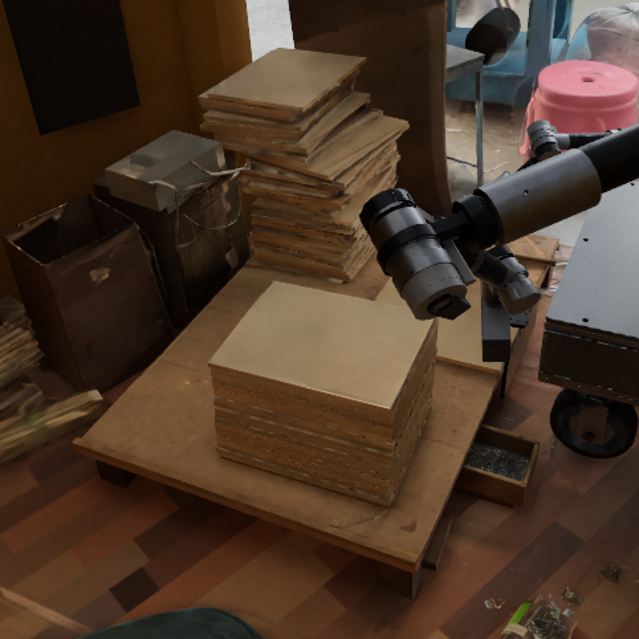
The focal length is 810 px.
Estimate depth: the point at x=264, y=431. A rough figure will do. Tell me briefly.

Close to 1.4 m.

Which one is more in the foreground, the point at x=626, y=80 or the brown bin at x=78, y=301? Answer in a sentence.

It's the brown bin at x=78, y=301.

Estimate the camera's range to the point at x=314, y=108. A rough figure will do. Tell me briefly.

Maybe 1.8 m.

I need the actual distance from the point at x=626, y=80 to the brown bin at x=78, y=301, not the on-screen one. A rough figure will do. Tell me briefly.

approx 2.0 m

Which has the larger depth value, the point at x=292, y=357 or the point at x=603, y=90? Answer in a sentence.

The point at x=603, y=90 lies farther out.

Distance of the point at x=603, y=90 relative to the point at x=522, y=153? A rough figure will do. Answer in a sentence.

It comes to 0.3 m.

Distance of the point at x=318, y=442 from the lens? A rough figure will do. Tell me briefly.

Around 1.3 m.

